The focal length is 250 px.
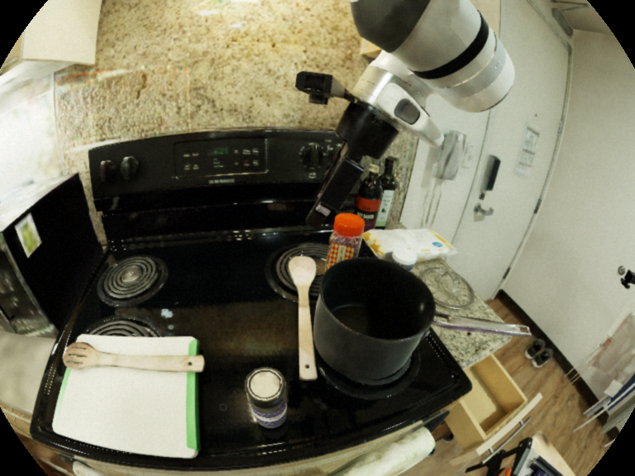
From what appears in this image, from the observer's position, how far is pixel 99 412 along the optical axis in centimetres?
18.9

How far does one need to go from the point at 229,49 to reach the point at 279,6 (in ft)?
0.60

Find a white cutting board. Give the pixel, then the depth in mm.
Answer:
(116,405), 211 mm

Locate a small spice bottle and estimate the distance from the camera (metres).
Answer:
(270, 419), 0.237 metres

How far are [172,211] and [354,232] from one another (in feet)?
1.57

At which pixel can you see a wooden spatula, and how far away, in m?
(124, 360), 0.271 m

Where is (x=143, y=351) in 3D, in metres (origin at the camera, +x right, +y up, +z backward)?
(-0.281, -0.184, -0.302)

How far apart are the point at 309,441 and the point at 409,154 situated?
85.3cm

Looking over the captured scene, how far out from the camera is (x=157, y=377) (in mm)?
273

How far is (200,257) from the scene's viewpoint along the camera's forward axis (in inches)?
22.34

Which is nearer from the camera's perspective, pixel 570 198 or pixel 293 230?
pixel 293 230

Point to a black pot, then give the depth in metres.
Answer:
(384, 327), 0.420 metres

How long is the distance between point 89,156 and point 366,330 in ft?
2.54

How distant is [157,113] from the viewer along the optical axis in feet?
1.68

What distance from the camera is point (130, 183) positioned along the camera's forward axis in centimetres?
49.0

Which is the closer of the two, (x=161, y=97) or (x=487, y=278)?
(x=161, y=97)

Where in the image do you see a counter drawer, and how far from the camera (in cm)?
(481, 415), 39.6 cm

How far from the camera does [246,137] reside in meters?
0.55

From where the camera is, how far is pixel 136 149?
0.47m

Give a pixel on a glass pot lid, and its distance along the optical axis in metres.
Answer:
[450, 287], 0.605 metres

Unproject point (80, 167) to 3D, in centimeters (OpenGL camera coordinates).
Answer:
(-72.4, 21.6, -48.8)

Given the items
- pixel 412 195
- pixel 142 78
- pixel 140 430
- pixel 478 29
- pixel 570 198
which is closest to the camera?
pixel 478 29

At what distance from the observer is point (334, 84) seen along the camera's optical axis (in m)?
0.22
